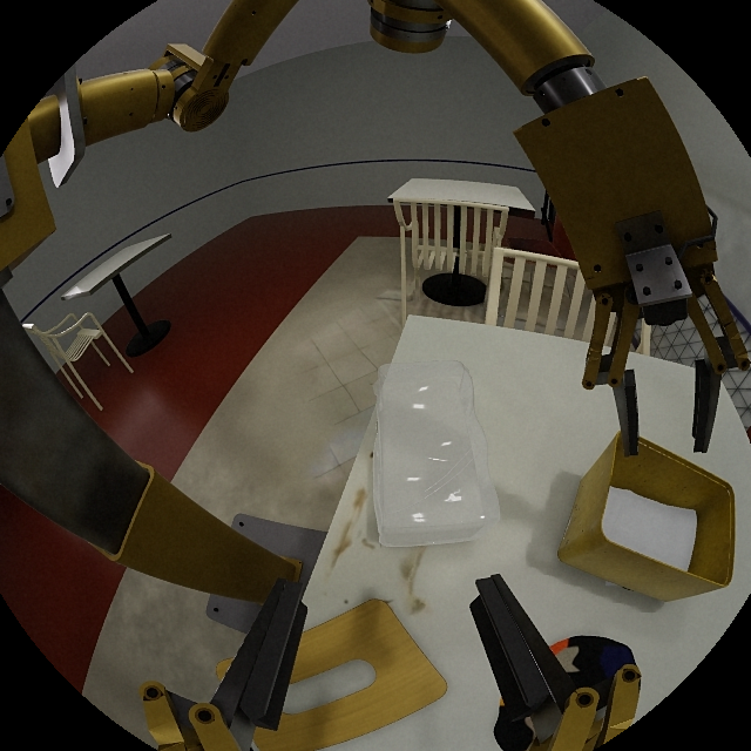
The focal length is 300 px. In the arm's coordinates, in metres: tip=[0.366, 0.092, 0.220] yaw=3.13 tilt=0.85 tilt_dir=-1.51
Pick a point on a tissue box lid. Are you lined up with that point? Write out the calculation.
Tissue box lid: pixel (410, 668)
Spot straight below the gripper: (395, 597)
Offset right in the picture: about 0.013 m
Offset up in the picture: about -0.077 m
Picture right, in the arm's axes = (cos(yaw), sin(yaw)) = (cos(3.13), sin(3.13)) = (-1.000, 0.012)
Picture up, in the arm's axes = (-sin(yaw), cos(yaw)) = (-0.012, -1.000)
Move = offset right * picture right + offset up * picture up = 0.013 * (-1.000, 0.012) + (-0.077) * (-0.012, -1.000) = (-0.012, 0.077) m
Target = tip + move = (0.366, 0.092) + (-0.012, 0.077) = (0.354, 0.169) m
Distance to move = sqrt((-0.012)^2 + 0.077^2) = 0.078 m
Lined up (within 0.02 m)? 0.078 >= 0.02, so no
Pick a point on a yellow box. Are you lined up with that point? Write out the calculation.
Yellow box: pixel (580, 545)
Spot straight below the gripper: (395, 597)
Offset right in the picture: about 0.175 m
Offset up in the picture: about 0.017 m
Picture right, in the arm's axes = (cos(yaw), sin(yaw)) = (cos(3.13), sin(3.13)) = (-1.000, 0.012)
Picture up, in the arm's axes = (-sin(yaw), cos(yaw)) = (-0.012, -1.000)
Move = offset right * picture right + offset up * picture up = 0.175 * (-1.000, 0.012) + 0.017 * (-0.012, -1.000) = (-0.175, -0.015) m
Target = tip + move = (0.366, 0.092) + (-0.175, -0.015) = (0.191, 0.077) m
Distance to move = sqrt((-0.175)^2 + (-0.015)^2) = 0.176 m
Lined up (within 0.02 m)? 0.176 >= 0.02, so no
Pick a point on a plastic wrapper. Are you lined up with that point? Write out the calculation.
Plastic wrapper: pixel (414, 405)
Spot straight below the gripper: (395, 597)
Offset right in the picture: about 0.027 m
Offset up in the picture: about 0.176 m
Picture right, in the arm's axes = (cos(yaw), sin(yaw)) = (cos(3.13), sin(3.13)) = (-1.000, 0.012)
Picture up, in the arm's axes = (-sin(yaw), cos(yaw)) = (-0.012, -1.000)
Move = offset right * picture right + offset up * picture up = 0.027 * (-1.000, 0.012) + 0.176 * (-0.012, -1.000) = (-0.029, -0.176) m
Target = tip + move = (0.366, 0.092) + (-0.029, -0.176) = (0.337, -0.084) m
Distance to move = sqrt((-0.029)^2 + (-0.176)^2) = 0.178 m
Lined up (within 0.02 m)? 0.178 >= 0.02, so no
